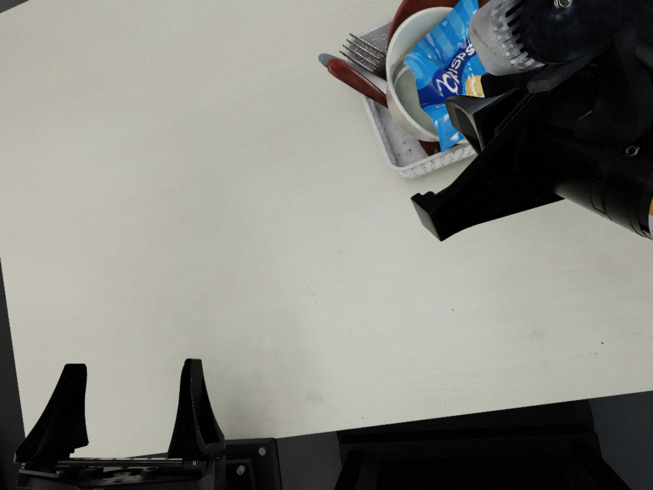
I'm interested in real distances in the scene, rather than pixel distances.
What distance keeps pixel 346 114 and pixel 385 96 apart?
10.0cm

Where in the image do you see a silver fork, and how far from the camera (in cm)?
(381, 71), 40.7 cm

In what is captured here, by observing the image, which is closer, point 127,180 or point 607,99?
point 607,99

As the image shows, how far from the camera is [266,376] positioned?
50.2 centimetres

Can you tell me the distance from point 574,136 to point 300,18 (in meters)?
0.45

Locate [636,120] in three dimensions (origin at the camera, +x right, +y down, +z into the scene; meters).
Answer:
(0.103, -0.041, 0.132)

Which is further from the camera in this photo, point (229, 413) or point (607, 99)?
point (229, 413)

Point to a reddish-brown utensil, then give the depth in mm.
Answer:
(338, 65), 375 mm

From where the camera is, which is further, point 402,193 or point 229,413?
point 229,413

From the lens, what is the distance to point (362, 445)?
0.97 m

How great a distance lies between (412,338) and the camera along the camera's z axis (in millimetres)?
462

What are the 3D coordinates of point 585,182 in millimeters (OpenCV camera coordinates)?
(105, -25, 161)

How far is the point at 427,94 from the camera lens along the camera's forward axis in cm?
34.5

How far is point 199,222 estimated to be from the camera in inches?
20.93

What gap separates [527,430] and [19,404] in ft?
5.74

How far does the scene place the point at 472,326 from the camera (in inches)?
17.62

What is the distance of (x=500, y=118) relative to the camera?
0.644 feet

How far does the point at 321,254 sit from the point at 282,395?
183 millimetres

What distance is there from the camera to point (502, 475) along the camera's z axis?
81.9 centimetres
